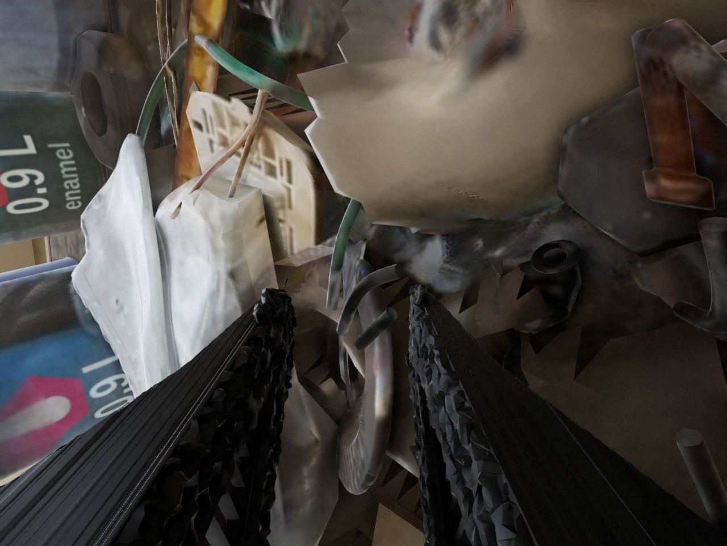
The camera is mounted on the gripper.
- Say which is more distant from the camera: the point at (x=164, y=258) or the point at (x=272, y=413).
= point at (x=164, y=258)
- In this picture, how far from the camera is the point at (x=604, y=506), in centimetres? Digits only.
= 3.7
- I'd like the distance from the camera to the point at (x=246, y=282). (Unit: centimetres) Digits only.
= 13.7
